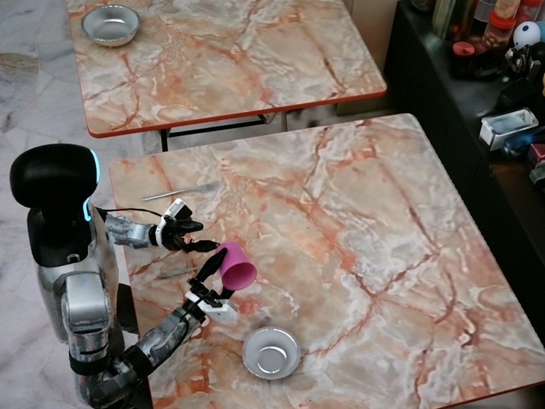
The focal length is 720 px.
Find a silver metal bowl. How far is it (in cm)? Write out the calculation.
Pixel: (99, 20)
Opposite edges: (80, 25), (139, 25)
Span in the image = 139 − 80 = 59 px
True span ≈ 17.5 cm
Distance from the camera = focal length × true span / span in the image = 720 × 17.5 / 59 = 213.6 cm
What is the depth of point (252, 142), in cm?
200.3
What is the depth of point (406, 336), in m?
1.656
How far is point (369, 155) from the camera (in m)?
2.005
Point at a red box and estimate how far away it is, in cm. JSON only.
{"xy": [542, 154], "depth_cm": 218.7}
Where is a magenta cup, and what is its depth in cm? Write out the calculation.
Pixel: (243, 275)
Opposite edges: (217, 247), (247, 286)
Span in the image = √((247 − 217)² + (286 − 247)²) = 49 px
True span ≈ 10.2 cm
Distance from the camera = focal length × true span / span in the image = 720 × 10.2 / 49 = 149.9 cm
